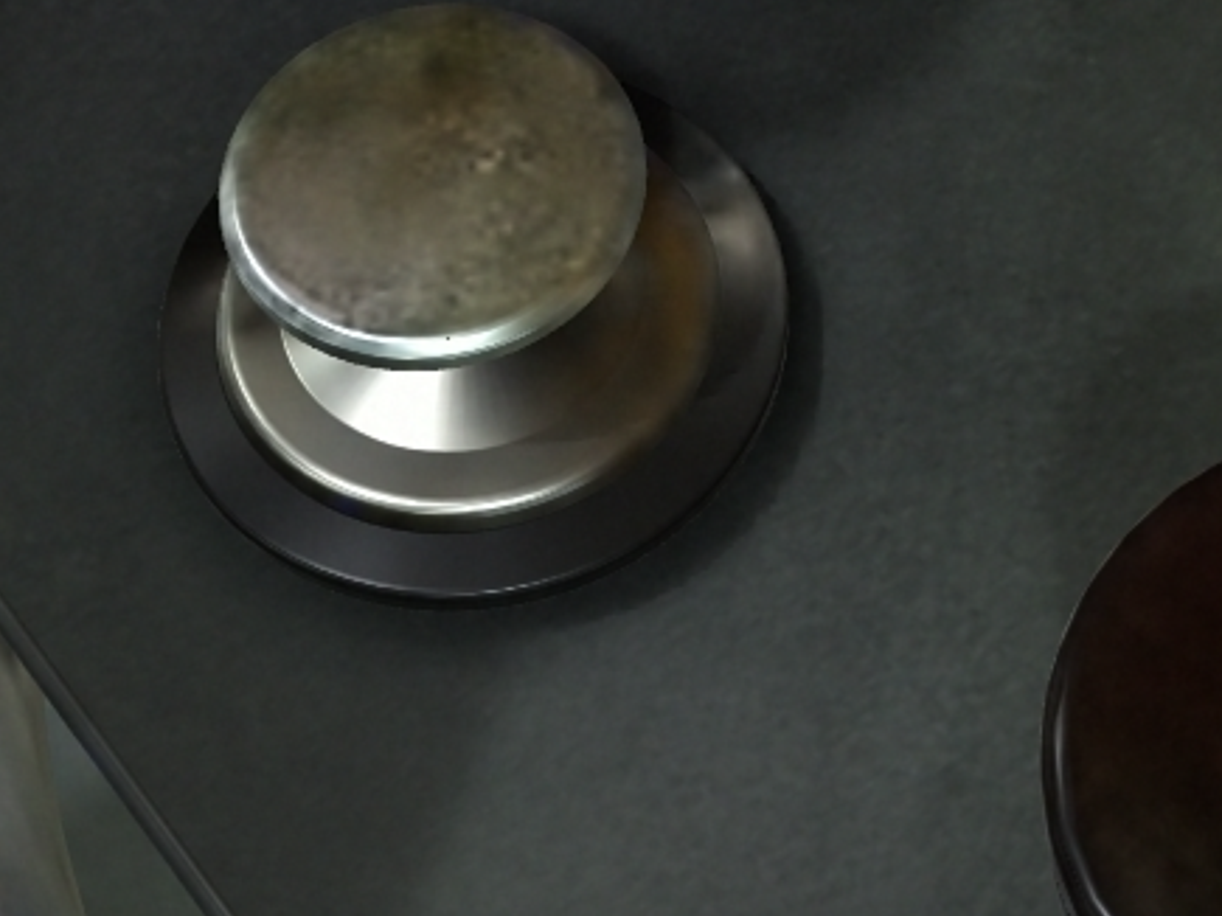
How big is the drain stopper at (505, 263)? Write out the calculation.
Physical size: about 7.3 cm
Edge pixels: (340, 595), (605, 64)
Size in the image = sqrt((605 - 340)^2 + (595 - 64)^2) = 593 px
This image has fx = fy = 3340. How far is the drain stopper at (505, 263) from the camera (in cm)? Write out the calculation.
Distance from the camera = focal length * physical size / size in the image = 3340 * 7.3 / 593 = 41.1 cm
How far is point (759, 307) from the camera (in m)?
0.430
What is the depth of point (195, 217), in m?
0.454
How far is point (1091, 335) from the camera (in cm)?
43.8
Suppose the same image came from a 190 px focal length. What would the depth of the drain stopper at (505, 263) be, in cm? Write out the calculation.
Distance from the camera = focal length * physical size / size in the image = 190 * 7.3 / 593 = 2.3 cm
